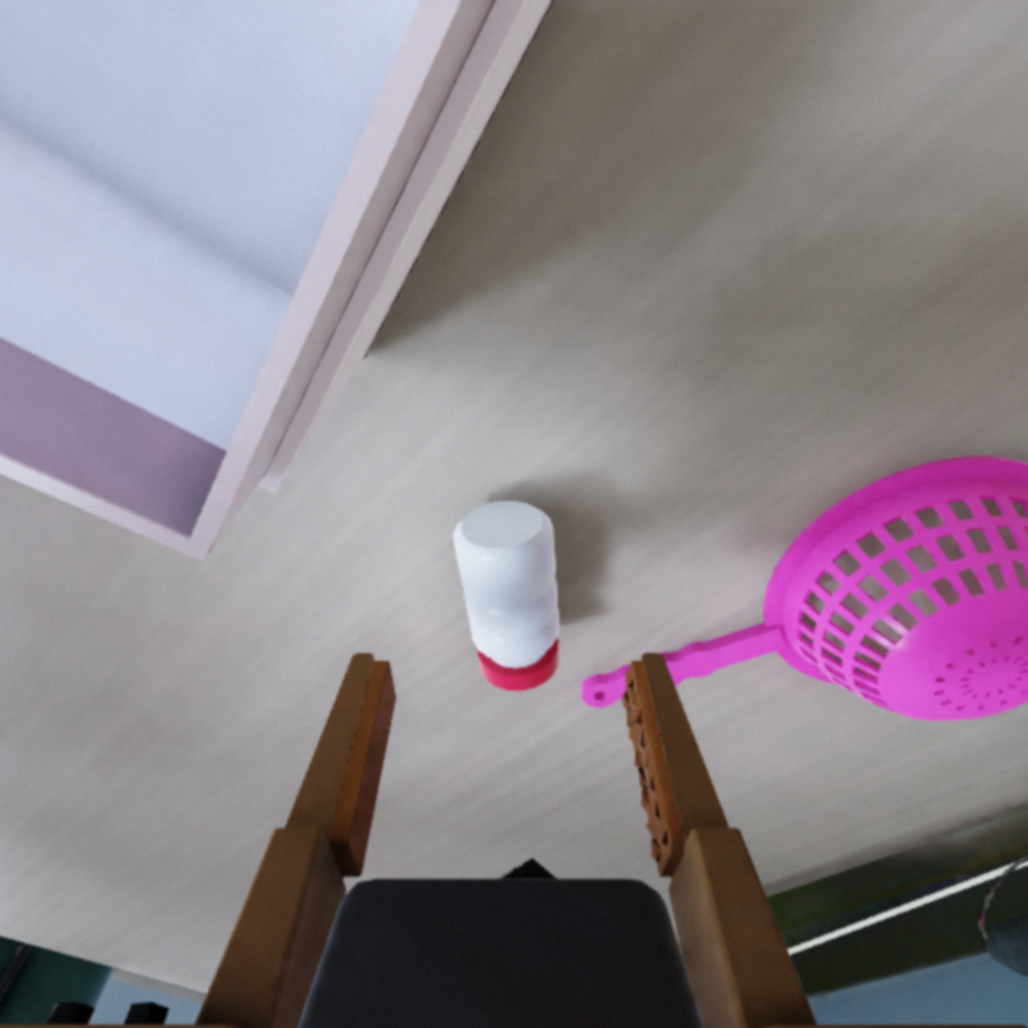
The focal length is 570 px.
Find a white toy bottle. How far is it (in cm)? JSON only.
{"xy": [509, 577], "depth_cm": 11.8}
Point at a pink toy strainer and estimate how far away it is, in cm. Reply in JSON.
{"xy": [915, 674], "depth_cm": 12.4}
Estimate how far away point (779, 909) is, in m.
0.238
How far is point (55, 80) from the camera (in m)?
0.086
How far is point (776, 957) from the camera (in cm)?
6.9
